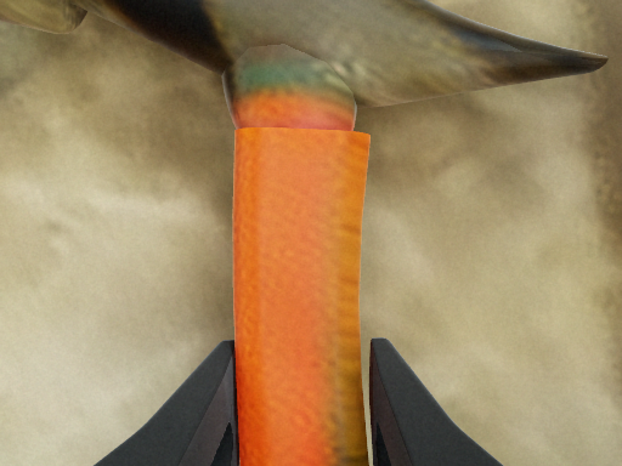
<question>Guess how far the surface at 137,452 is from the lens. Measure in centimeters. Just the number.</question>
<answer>7.3</answer>
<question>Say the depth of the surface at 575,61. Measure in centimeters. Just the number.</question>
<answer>10.8</answer>
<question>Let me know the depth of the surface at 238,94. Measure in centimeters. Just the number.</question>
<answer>10.2</answer>
